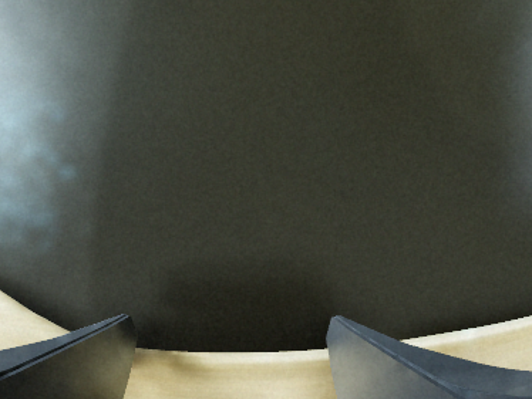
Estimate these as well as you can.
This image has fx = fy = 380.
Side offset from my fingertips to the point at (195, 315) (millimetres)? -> Roughly 12 mm to the left.
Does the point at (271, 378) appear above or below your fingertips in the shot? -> The point at (271, 378) appears below the fingertips in the shot.
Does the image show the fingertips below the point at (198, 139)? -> Yes.
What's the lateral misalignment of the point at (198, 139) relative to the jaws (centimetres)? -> From here, 1.2 cm to the left.
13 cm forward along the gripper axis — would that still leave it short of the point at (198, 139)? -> no
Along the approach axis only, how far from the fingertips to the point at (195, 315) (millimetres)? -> That'd be 10 mm.
